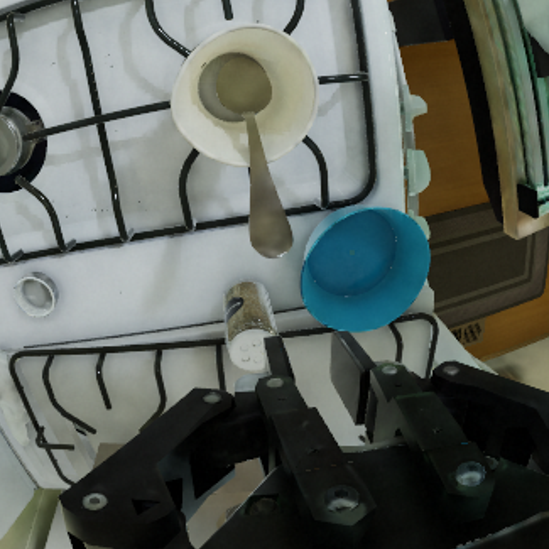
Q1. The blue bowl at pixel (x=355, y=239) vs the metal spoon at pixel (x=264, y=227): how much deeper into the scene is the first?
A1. Around 0.176m

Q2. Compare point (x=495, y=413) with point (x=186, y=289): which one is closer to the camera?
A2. Point (x=495, y=413)

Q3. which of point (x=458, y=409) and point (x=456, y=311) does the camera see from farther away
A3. Point (x=456, y=311)

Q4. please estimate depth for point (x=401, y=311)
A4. Around 0.392m

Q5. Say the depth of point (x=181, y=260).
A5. Around 0.388m

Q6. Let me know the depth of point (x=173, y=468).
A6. Around 0.091m

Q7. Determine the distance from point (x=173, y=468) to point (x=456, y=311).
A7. Around 1.744m

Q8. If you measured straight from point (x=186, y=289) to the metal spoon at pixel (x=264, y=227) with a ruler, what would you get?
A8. Around 0.196m

